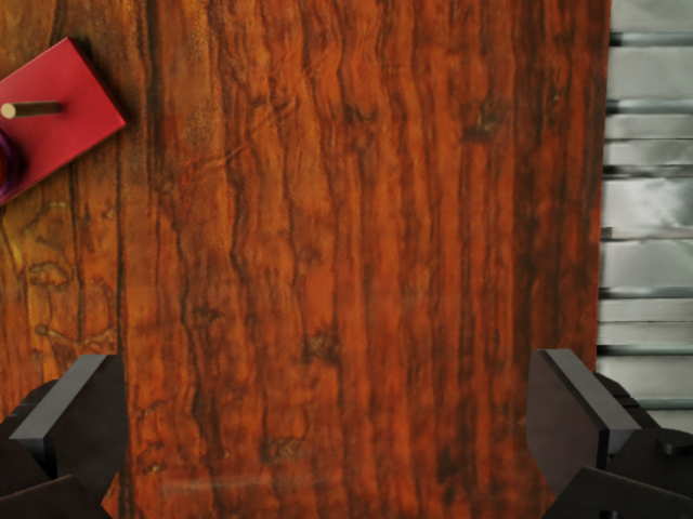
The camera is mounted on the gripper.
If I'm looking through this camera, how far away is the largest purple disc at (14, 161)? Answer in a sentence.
The largest purple disc at (14, 161) sits 436 mm from the camera.
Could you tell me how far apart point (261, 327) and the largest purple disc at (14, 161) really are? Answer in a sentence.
Measured in 3D, the distance from point (261, 327) to the largest purple disc at (14, 161) is 181 mm.
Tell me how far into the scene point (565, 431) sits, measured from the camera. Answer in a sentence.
In camera coordinates, point (565, 431) has a depth of 126 mm.
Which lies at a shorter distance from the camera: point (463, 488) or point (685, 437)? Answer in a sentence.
The nearer to the camera, of point (463, 488) and point (685, 437), is point (685, 437).
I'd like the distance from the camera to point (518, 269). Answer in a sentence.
The camera is separated from point (518, 269) by 476 mm.
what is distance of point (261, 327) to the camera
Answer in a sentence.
The range from the camera to point (261, 327) is 484 mm.
